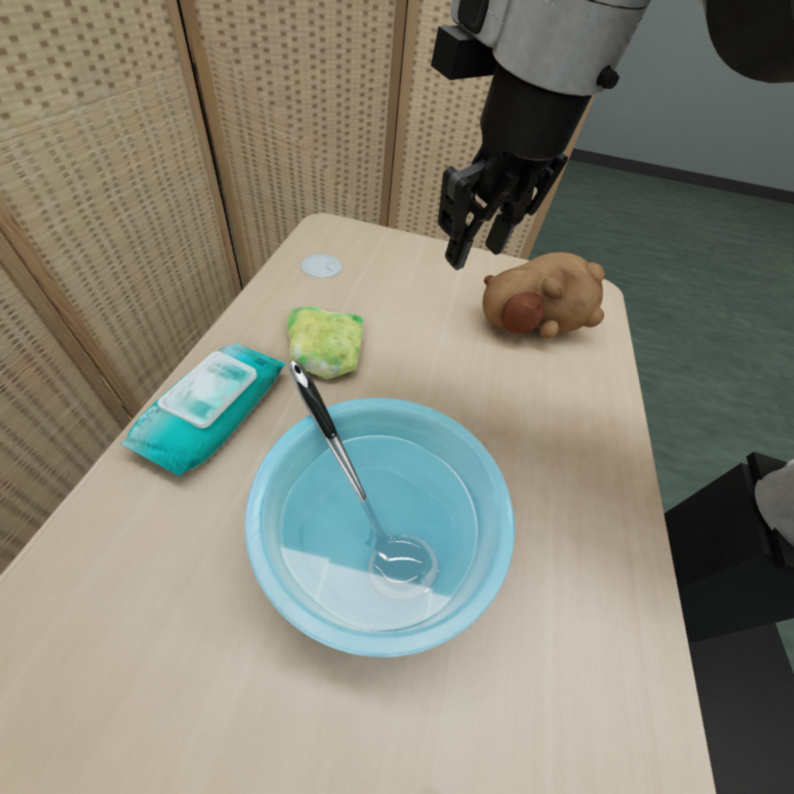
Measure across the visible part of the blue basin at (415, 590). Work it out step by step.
Actual span ≈ 25.3 cm
Endpoints: (245, 527), (514, 527)
Span in the image = 514 - 245 = 269 px
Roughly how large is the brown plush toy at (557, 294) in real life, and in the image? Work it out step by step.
Actual span ≈ 19.2 cm
Endpoints: (483, 293), (603, 295)
Span in the image = √((603 - 483)² + (295 - 293)²) = 120 px
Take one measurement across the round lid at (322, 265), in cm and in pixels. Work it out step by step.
Actual span ≈ 7.8 cm
Endpoints: (300, 265), (341, 265)
Span in the image = 341 - 300 = 41 px
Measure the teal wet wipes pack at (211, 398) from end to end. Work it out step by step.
Actual span ≈ 18.6 cm
Endpoints: (151, 460), (258, 352)
Span in the image = √((258 - 151)² + (460 - 352)²) = 152 px
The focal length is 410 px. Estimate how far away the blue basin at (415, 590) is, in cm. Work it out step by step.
Depth = focal length · actual span / span in the image = 410 · 25.3 / 269 = 38.6 cm
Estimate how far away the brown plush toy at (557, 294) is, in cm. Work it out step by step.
Depth = focal length · actual span / span in the image = 410 · 19.2 / 120 = 65.6 cm
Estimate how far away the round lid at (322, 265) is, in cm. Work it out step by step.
Depth = focal length · actual span / span in the image = 410 · 7.8 / 41 = 78.0 cm
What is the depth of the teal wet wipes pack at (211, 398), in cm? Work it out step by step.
Depth = focal length · actual span / span in the image = 410 · 18.6 / 152 = 50.2 cm
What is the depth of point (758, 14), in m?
0.18
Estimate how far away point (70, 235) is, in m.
0.71
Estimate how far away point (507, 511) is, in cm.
40.4
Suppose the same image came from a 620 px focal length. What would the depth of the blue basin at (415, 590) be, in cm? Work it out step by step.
Depth = focal length · actual span / span in the image = 620 · 25.3 / 269 = 58.3 cm
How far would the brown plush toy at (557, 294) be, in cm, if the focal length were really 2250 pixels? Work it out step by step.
Depth = focal length · actual span / span in the image = 2250 · 19.2 / 120 = 360.0 cm
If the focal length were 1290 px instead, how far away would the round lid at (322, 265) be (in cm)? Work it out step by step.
Depth = focal length · actual span / span in the image = 1290 · 7.8 / 41 = 245.4 cm
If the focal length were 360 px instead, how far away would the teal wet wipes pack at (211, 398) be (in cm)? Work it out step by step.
Depth = focal length · actual span / span in the image = 360 · 18.6 / 152 = 44.1 cm
